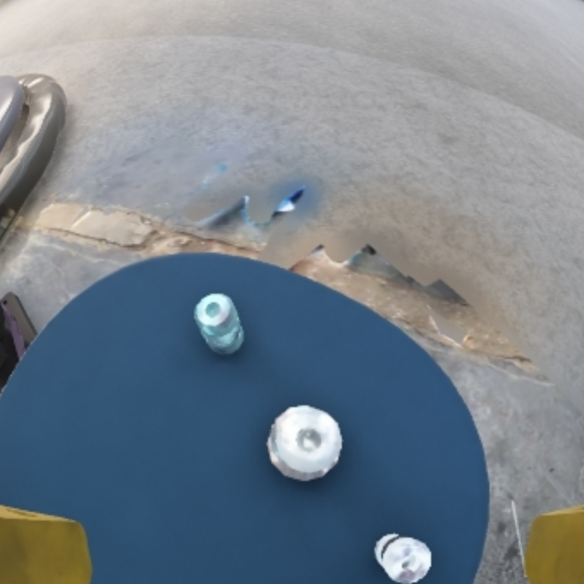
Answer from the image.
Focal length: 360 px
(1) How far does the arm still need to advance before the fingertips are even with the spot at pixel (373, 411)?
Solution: 8.2 cm
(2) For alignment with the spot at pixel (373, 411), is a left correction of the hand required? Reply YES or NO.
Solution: NO
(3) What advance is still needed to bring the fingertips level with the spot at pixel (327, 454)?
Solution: 5.4 cm
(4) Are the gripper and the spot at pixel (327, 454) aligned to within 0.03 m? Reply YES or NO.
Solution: YES
